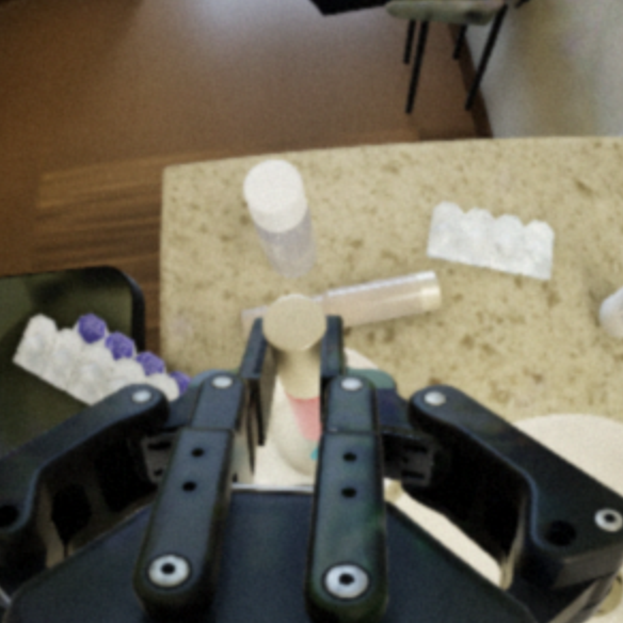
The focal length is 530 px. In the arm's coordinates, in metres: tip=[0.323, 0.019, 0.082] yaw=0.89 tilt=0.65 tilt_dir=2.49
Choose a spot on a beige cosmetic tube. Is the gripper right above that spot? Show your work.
Beige cosmetic tube: pixel (380, 299)
Where the gripper would land: (303, 352)
Gap right in the picture ≈ 0.039 m
Gap up in the picture ≈ 0.056 m
Picture right, in the arm's axes = (cos(yaw), sin(yaw)) = (cos(0.89), sin(0.89)) = (0.629, 0.777)
Picture up, in the arm's axes = (-sin(yaw), cos(yaw)) = (-0.777, 0.629)
Move = gap right × picture right + gap up × picture up = 0.039 × (0.629, 0.777) + 0.056 × (-0.777, 0.629) = (-0.019, 0.066) m
New position = tip + move = (0.323, 0.019) + (-0.019, 0.066) = (0.304, 0.085) m
Distance to move = √((-0.019)² + 0.066²) = 0.069 m
Lined up (within 0.02 m)? 0.069 ≥ 0.02, so no
